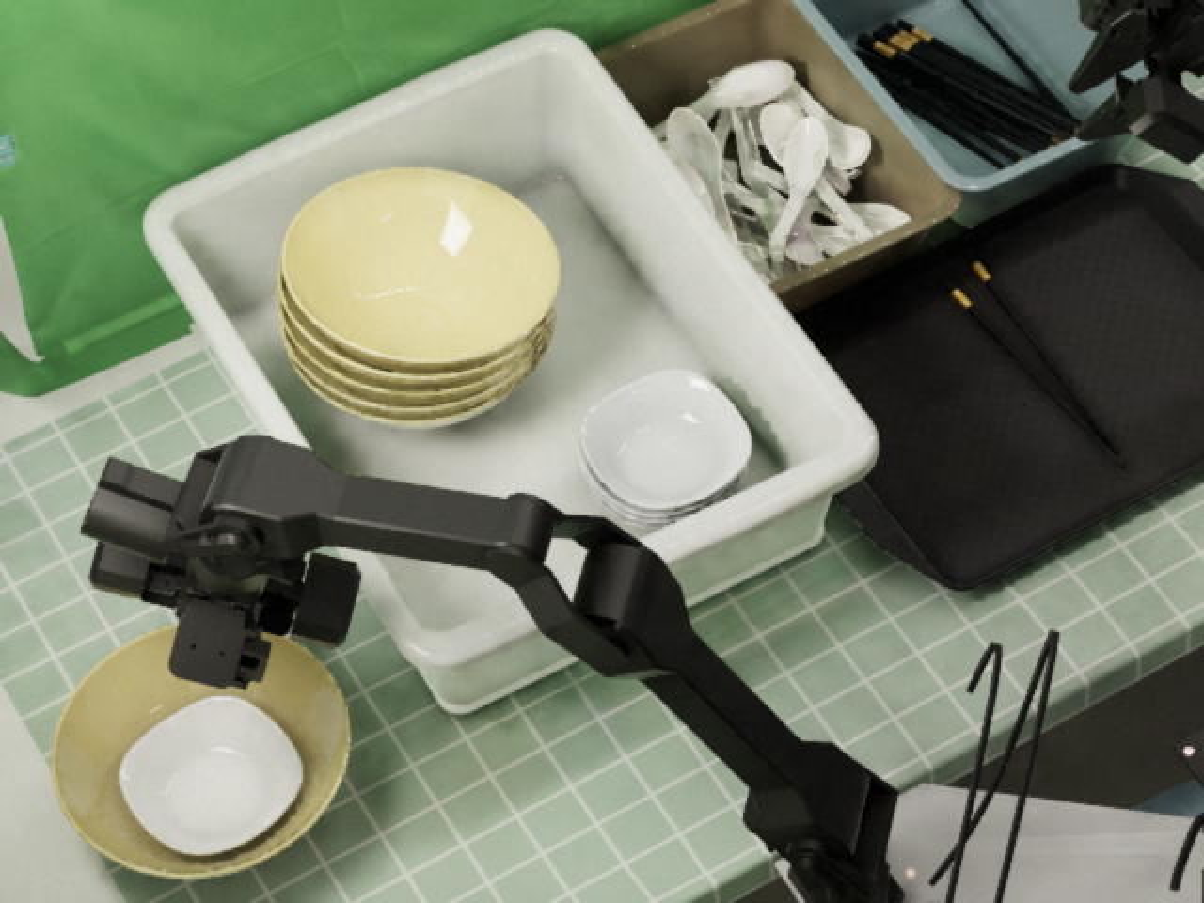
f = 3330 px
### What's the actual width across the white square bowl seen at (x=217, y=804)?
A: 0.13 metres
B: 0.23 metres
A

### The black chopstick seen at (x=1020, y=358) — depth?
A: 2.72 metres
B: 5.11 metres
A

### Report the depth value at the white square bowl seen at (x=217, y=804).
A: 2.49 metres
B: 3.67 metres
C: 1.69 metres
A

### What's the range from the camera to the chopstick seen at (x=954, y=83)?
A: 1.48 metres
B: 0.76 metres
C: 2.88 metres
C

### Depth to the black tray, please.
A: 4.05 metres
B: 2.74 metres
B

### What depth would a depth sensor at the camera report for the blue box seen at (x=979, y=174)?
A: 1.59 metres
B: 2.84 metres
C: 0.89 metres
B

